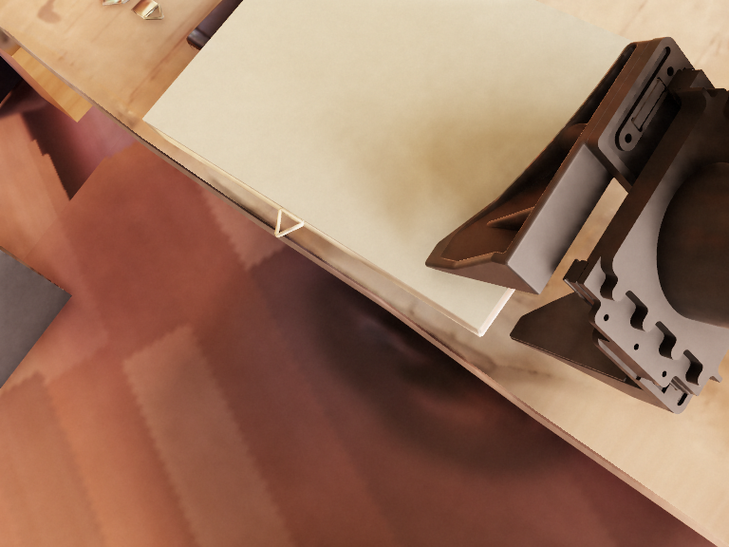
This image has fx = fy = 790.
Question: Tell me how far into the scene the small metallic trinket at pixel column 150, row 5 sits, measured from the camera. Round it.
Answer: 54 cm.

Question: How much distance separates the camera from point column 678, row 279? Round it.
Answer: 27 cm.

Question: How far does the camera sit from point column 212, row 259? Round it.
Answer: 58 cm.

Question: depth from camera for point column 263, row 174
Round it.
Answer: 40 cm.

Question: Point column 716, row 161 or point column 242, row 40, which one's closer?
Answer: Point column 716, row 161.

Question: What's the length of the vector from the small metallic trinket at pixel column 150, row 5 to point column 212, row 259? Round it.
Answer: 18 cm.

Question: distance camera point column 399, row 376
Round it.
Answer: 52 cm.

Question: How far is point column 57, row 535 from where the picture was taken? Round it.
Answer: 53 cm.

